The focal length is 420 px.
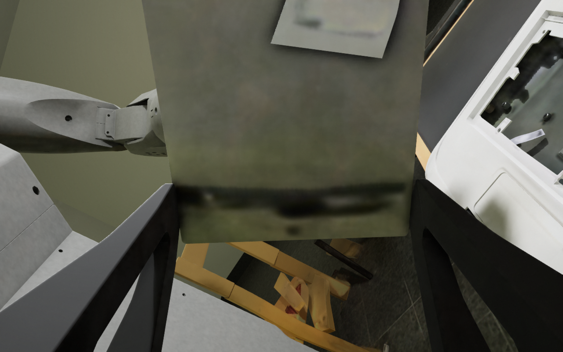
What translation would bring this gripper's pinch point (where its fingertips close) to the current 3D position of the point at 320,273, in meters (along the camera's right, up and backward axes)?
(0.172, -0.432, -1.759)

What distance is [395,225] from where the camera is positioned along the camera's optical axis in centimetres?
13.3

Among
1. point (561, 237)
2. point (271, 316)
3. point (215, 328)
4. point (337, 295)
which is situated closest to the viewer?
point (561, 237)

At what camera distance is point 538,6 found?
30.8cm

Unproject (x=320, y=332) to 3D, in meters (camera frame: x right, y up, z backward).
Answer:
(0.138, -0.556, -1.483)

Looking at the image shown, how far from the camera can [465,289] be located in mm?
1306

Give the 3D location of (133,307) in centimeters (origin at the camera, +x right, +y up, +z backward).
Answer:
(-4.1, -3.6, -11.5)

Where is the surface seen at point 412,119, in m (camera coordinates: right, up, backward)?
(0.037, 0.016, -0.120)

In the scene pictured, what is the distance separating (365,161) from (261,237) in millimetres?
41

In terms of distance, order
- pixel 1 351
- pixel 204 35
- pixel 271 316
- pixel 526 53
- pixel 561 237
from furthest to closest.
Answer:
pixel 271 316 → pixel 526 53 → pixel 561 237 → pixel 204 35 → pixel 1 351

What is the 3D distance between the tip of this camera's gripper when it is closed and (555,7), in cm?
27.2

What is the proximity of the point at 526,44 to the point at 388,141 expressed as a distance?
0.829 ft

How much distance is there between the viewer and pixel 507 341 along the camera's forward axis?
1081 mm

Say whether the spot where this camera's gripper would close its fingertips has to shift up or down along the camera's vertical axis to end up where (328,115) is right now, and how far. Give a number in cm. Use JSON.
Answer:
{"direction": "up", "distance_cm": 2.3}

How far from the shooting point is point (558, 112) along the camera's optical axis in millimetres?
275

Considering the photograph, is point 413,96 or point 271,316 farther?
point 271,316

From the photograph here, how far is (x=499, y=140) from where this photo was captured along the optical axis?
0.950ft

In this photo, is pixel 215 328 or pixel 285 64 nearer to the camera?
pixel 285 64

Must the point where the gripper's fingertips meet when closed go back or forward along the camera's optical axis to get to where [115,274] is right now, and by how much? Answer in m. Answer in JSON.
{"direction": "back", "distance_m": 0.045}

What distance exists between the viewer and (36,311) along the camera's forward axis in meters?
0.074

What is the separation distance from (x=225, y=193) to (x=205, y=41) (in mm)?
45

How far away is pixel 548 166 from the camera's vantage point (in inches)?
10.26

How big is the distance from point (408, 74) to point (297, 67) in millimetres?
31

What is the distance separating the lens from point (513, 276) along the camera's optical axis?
8.0 cm

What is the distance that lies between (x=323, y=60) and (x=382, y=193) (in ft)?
0.145

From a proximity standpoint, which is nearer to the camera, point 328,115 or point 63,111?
point 328,115

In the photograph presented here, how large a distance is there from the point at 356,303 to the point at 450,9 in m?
1.569
